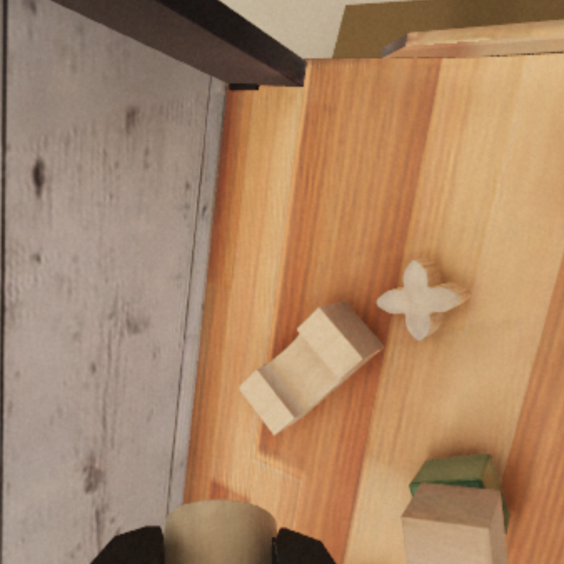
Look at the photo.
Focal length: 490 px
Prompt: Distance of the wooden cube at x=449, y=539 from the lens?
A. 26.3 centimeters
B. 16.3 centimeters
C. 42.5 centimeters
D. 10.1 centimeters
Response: B

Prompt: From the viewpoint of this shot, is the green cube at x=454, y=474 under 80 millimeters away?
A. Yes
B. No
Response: B

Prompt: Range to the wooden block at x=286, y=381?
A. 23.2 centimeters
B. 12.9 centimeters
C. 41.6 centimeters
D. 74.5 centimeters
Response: A

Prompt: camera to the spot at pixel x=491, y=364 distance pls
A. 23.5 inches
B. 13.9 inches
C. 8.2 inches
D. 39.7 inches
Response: C

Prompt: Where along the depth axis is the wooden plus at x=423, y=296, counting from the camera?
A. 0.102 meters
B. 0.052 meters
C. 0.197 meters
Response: C

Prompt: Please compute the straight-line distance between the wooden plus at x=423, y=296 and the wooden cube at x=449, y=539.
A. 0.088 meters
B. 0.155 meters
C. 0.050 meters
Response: A

